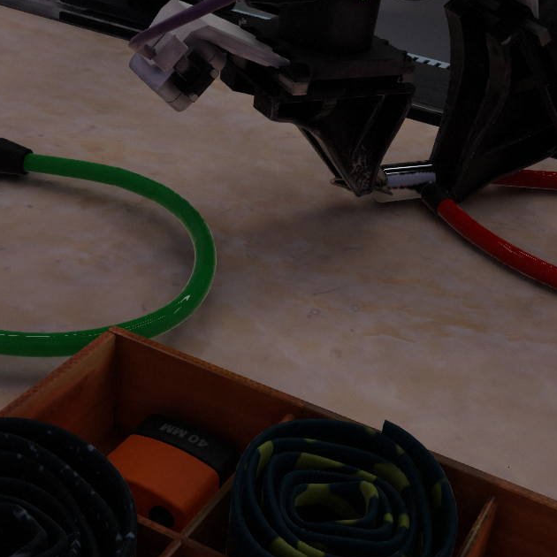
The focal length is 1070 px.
Question: Could you tell me how far apart the surface at <299, 1> and the surface at <65, 469> really are? Use centimetres.
Answer: 31.8 centimeters.

Question: distance from camera to the surface at <299, 1>? Use centimetres.
Answer: 57.1 centimeters.

Question: Tell me the distance between the camera and the surface at <63, 515>. Use centimetres.
Answer: 34.2 centimeters.

Question: What's the distance to the surface at <95, 347> from the camera position? Use centimetres.
Answer: 44.1 centimeters.

Question: Estimate depth: the surface at <171, 117>. Use centimetres.
Answer: 80.9 centimeters.

Question: What's farther from the viewpoint: the surface at <125, 349> or the surface at <400, 195>?
Answer: The surface at <400, 195>.

Question: More than 70 centimeters between the camera and the surface at <65, 469>? (Y/N)
Answer: N.

Question: Distance from the surface at <171, 117> to the surface at <63, 515>? Use centimetres.
Answer: 50.7 centimeters.

